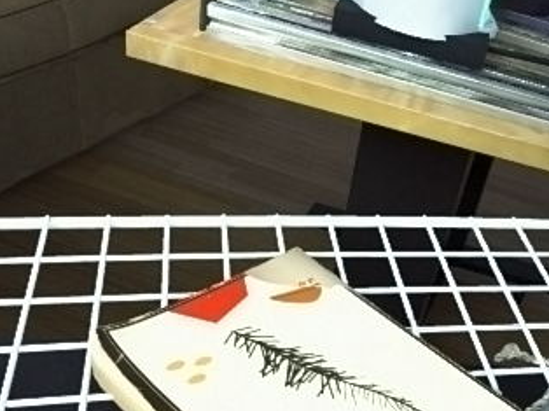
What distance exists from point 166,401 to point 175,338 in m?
0.031

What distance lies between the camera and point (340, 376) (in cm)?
25.4

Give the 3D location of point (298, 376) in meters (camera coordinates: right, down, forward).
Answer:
(0.009, 0.064, 0.252)

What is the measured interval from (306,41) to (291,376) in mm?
560

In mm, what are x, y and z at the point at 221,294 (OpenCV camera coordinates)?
(-22, 37, 287)

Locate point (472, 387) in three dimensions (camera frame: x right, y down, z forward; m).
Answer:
(0.077, 0.071, 0.254)

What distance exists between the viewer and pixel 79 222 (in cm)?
34.5

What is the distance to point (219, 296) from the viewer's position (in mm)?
286

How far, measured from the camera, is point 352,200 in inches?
38.65

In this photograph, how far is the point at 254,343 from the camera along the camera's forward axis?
0.265 m

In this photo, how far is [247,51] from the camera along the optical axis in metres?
0.781

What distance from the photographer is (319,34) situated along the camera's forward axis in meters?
0.755

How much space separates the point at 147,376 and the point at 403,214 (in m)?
0.745

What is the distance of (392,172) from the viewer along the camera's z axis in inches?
36.59

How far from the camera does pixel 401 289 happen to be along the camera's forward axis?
1.031ft
